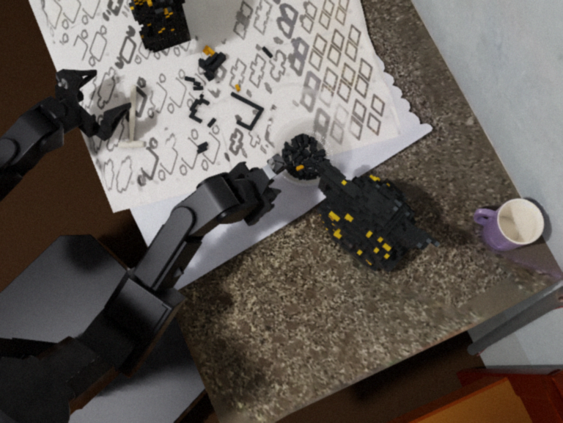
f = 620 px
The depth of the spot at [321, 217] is 1.25 m.
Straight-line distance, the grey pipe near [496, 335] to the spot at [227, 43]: 1.04 m.
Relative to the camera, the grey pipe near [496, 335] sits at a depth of 1.69 m.
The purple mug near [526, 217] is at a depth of 1.25 m.
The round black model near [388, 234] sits 1.13 m from the camera.
